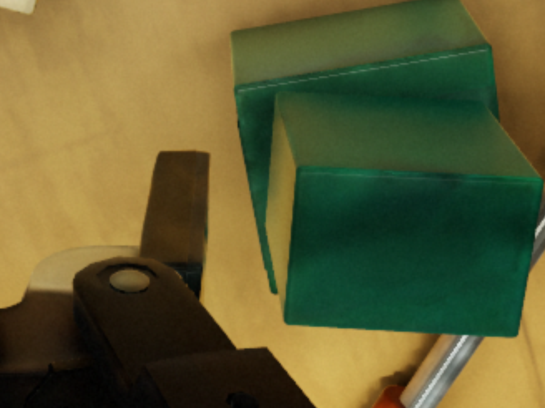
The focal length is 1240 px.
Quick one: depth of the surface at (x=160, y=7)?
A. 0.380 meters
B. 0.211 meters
B
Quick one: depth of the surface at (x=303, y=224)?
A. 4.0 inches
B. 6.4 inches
B
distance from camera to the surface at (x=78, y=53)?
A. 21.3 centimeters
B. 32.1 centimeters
A
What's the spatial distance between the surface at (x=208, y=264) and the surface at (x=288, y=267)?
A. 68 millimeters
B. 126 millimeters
A
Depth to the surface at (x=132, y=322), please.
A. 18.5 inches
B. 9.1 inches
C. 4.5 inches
C
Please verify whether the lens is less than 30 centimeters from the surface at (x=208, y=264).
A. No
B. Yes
B
